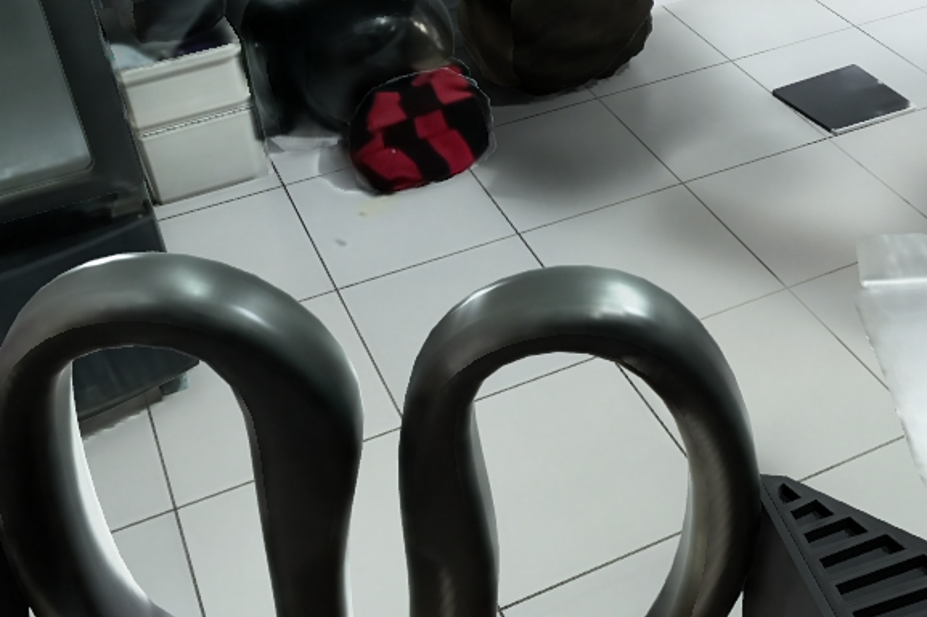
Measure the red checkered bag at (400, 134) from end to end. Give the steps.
True size: about 24.8 cm
Edges: (348, 147), (489, 112)
Size in the image = sqrt((489 - 348)^2 + (147 - 112)^2) = 145 px
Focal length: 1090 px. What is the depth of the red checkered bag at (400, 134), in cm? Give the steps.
Depth = focal length * true size / size in the image = 1090 * 24.8 / 145 = 186.4 cm
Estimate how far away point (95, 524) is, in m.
0.127
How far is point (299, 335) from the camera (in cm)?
10.8
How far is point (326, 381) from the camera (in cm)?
10.9
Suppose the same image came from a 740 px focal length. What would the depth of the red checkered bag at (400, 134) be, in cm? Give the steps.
Depth = focal length * true size / size in the image = 740 * 24.8 / 145 = 126.6 cm
